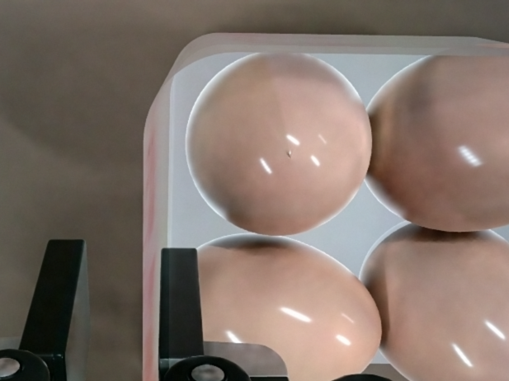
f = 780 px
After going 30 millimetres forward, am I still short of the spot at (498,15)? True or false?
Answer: True
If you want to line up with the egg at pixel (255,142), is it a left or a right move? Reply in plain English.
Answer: With the gripper as reference, the egg at pixel (255,142) sits to the right.
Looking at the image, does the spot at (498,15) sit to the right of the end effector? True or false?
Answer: True
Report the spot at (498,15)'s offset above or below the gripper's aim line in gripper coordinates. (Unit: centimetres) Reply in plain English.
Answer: The gripper's vertical error to the spot at (498,15), expressed in its own frame, is 4.2 centimetres up.
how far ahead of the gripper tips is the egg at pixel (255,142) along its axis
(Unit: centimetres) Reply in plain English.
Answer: For the fingertips to be even with the egg at pixel (255,142), the arm must advance 0.8 centimetres.
